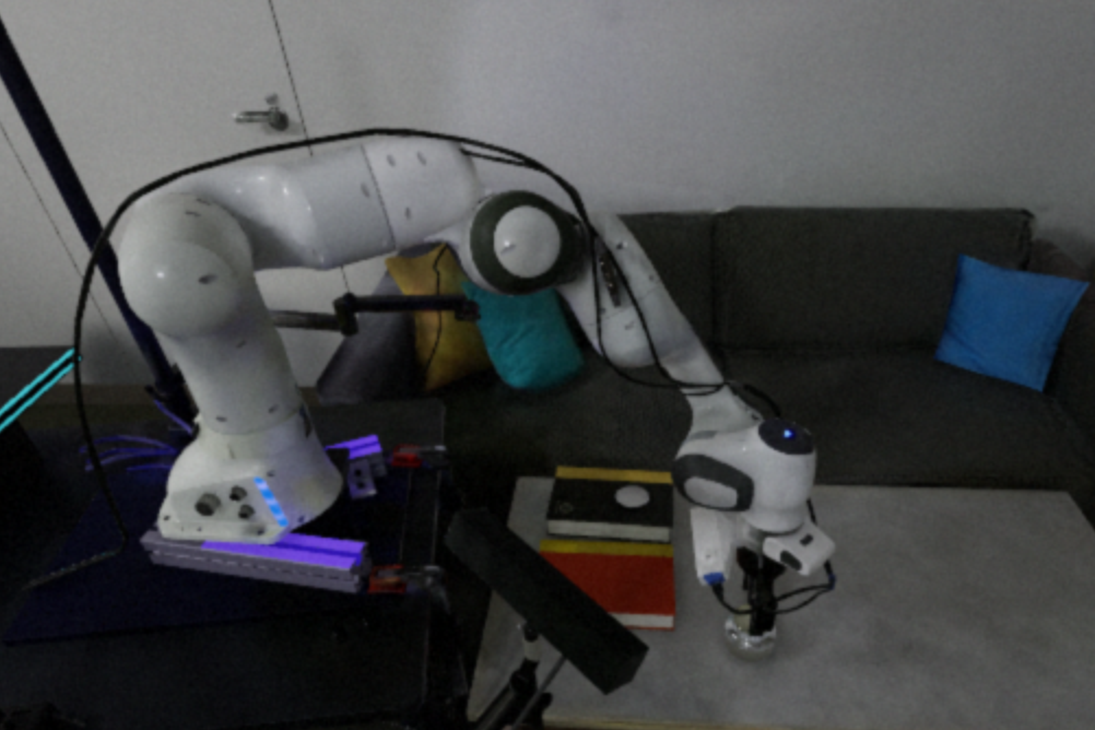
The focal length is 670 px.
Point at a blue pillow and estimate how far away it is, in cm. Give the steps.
Location: (1030, 315)
Opposite edges: (996, 378), (1023, 271)
Size in the image = sqrt((1023 - 996)^2 + (378 - 271)^2) = 110 px
Physical size ≈ 25.8 cm
Depth = focal length * physical size / size in the image = 670 * 25.8 / 110 = 157.1 cm
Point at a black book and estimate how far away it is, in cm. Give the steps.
Location: (586, 516)
Opposite edges: (551, 499), (672, 508)
Size in the image = sqrt((672 - 551)^2 + (508 - 499)^2) = 121 px
Physical size ≈ 23.7 cm
Depth = focal length * physical size / size in the image = 670 * 23.7 / 121 = 131.2 cm
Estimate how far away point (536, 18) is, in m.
1.65
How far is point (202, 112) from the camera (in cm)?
186.0
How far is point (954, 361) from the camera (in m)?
1.72
